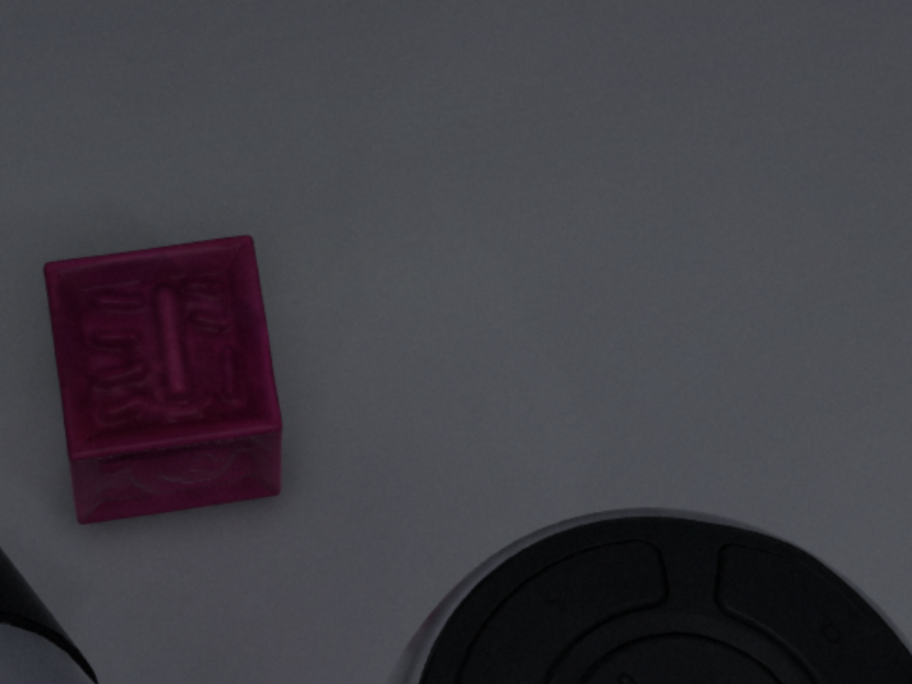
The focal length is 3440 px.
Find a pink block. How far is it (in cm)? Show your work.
Location: (136, 421)
Opposite edges: (60, 393), (272, 364)
Size in the image = √((272 - 60)² + (393 - 364)²) = 214 px
Physical size ≈ 5.3 cm
Distance from the camera = focal length × physical size / size in the image = 3440 × 5.3 / 214 = 85.2 cm
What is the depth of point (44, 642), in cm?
49.7
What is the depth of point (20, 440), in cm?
90.7
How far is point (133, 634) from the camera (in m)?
0.890
